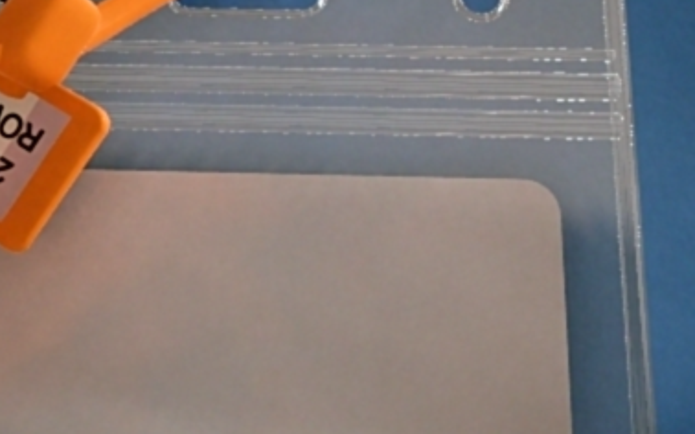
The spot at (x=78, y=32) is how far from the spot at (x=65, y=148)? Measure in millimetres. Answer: 9 mm
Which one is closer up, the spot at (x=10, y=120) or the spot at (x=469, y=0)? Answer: the spot at (x=10, y=120)
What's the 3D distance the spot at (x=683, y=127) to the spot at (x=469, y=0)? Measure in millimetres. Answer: 31 mm
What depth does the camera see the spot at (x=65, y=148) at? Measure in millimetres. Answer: 57 mm
